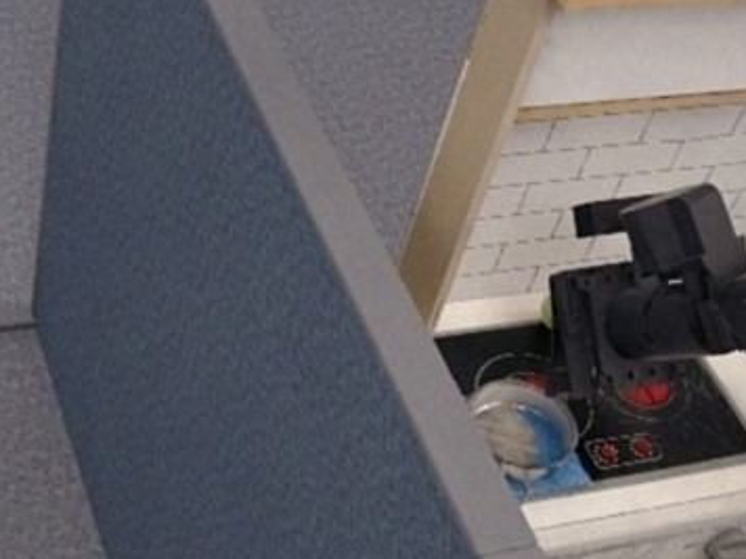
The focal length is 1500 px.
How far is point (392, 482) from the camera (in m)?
1.05
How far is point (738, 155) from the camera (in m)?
1.40
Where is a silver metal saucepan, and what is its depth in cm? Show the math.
Location: (516, 440)
Edge pixels: (501, 379), (553, 472)
Apparent size = sqrt((553 - 501)^2 + (472 - 379)^2) = 107 px
Real size: about 9.6 cm
Depth = focal length * real size / apparent size = 1500 * 9.6 / 107 = 134.6 cm
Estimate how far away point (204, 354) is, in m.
1.42
